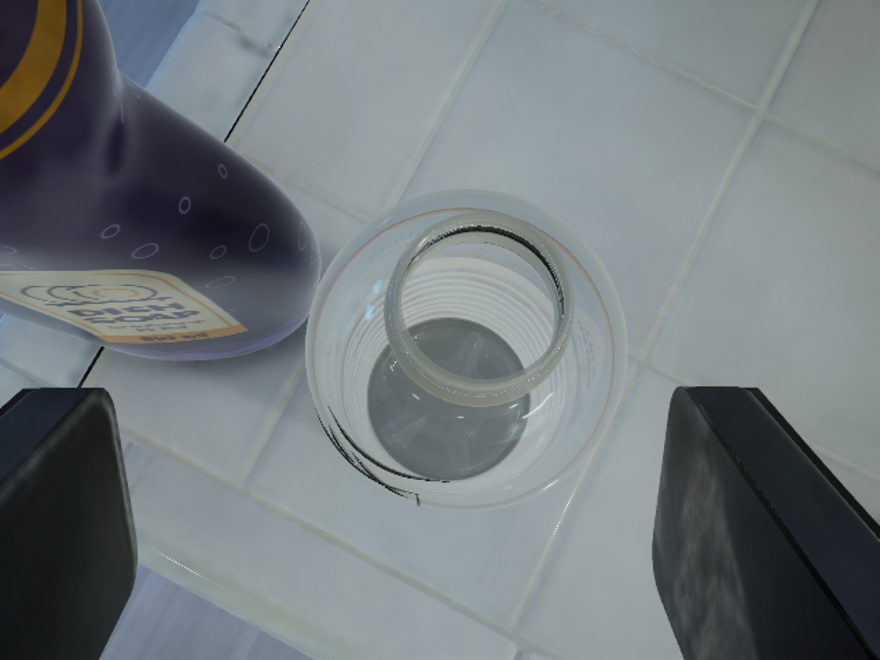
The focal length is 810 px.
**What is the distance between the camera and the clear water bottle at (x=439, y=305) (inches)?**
10.6 inches.

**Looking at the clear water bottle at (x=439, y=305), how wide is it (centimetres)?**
5.6 centimetres.

